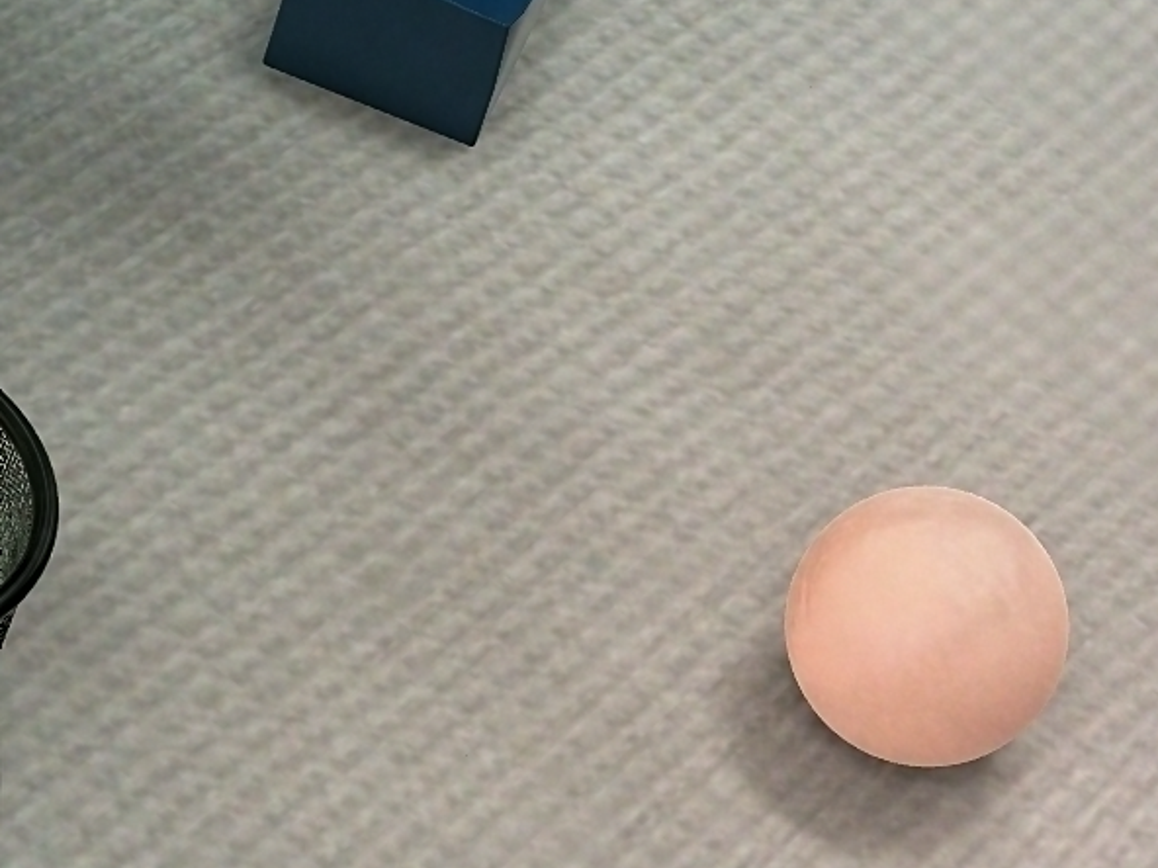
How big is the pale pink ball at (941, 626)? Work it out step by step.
Real size ≈ 6.1 cm
Opposite edges: (784, 626), (1067, 626)
Size in the image = 1067 - 784 = 283 px
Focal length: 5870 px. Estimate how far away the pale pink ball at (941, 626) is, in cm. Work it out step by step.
Distance from the camera = focal length × real size / size in the image = 5870 × 6.1 / 283 = 126.5 cm
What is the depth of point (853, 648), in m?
1.259
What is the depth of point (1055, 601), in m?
1.275
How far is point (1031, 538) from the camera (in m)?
1.280
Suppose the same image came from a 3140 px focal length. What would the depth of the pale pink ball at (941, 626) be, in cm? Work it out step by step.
Distance from the camera = focal length × real size / size in the image = 3140 × 6.1 / 283 = 67.7 cm
